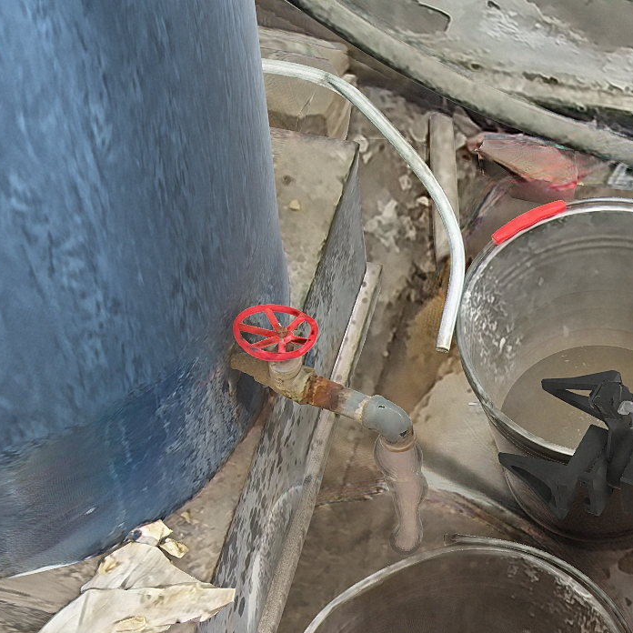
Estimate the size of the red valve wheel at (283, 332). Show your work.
Actual size: about 7.7 cm
Endpoints: (233, 332), (318, 332)
Size in the image = 318 - 233 = 85 px
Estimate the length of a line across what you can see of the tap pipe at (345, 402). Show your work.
Actual size: about 19.3 cm
Endpoints: (236, 345), (417, 440)
Size in the image = sqrt((417 - 236)^2 + (440 - 345)^2) = 204 px
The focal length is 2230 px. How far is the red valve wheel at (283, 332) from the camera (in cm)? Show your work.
Distance from the camera = focal length * actual size / size in the image = 2230 * 7.7 / 85 = 202.0 cm
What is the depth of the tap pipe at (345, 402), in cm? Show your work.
Distance from the camera = focal length * actual size / size in the image = 2230 * 19.3 / 204 = 211.0 cm
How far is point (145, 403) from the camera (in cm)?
200.7
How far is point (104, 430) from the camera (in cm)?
199.5
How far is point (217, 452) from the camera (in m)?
2.17
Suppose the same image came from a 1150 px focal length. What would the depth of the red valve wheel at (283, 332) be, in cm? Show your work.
Distance from the camera = focal length * actual size / size in the image = 1150 * 7.7 / 85 = 104.2 cm
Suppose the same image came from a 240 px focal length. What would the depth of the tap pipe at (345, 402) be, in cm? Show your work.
Distance from the camera = focal length * actual size / size in the image = 240 * 19.3 / 204 = 22.7 cm
